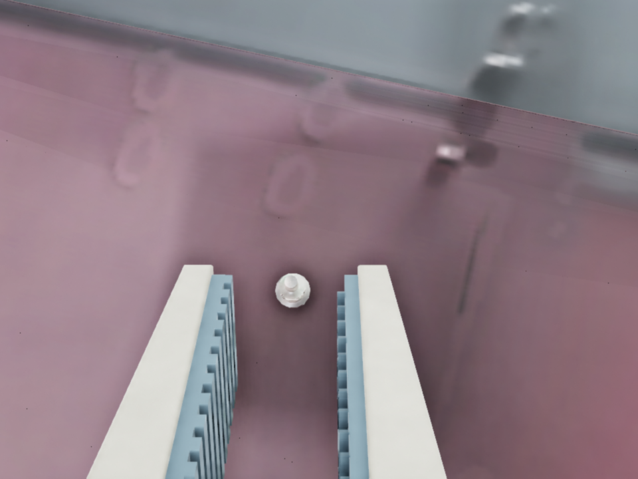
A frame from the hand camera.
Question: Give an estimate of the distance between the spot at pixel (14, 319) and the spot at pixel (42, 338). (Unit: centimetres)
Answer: 0.6 cm

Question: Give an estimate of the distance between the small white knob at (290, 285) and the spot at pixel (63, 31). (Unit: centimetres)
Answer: 6.8 cm

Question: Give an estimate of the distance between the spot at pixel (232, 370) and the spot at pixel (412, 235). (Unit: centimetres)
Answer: 4.9 cm

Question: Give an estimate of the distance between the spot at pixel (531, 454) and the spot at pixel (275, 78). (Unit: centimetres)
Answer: 8.2 cm

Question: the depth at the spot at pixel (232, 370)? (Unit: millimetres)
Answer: 140 mm

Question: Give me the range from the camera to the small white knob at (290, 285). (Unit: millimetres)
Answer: 163 mm

